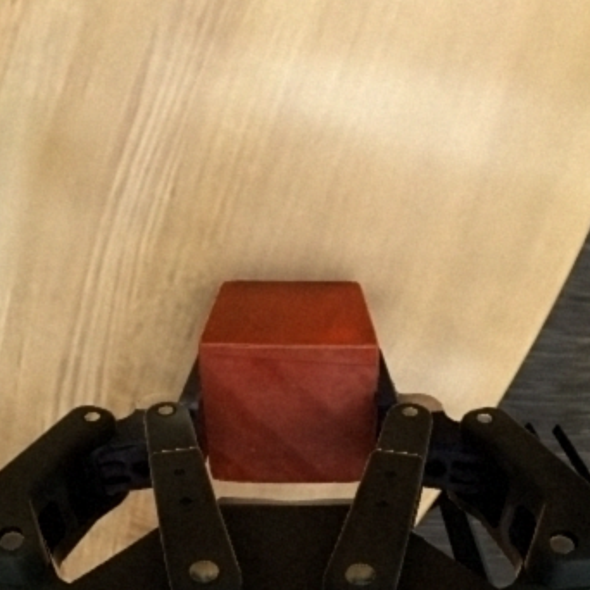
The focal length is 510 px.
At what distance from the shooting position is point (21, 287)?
191mm

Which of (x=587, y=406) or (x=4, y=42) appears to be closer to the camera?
(x=4, y=42)

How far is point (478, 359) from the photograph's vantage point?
0.20 meters

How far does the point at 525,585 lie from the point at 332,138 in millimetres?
144

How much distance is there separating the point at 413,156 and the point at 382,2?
0.06 m

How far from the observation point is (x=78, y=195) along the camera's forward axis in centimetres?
17.7

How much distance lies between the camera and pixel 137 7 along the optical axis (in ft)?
0.50

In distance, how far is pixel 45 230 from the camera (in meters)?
0.18

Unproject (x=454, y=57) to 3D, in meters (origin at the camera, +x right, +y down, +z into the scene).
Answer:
(0.056, -0.081, 0.159)

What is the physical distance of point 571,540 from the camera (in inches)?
3.27

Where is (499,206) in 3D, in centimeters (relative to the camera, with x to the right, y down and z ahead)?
(7.6, -3.1, 17.8)

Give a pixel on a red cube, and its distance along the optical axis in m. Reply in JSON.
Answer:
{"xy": [316, 383], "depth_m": 0.141}

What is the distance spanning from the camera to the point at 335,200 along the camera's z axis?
17.7cm

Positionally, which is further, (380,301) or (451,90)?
(380,301)

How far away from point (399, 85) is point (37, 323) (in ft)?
0.56

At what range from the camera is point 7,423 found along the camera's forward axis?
0.22 m

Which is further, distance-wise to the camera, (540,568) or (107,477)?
(107,477)

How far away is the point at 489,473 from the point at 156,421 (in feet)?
0.28
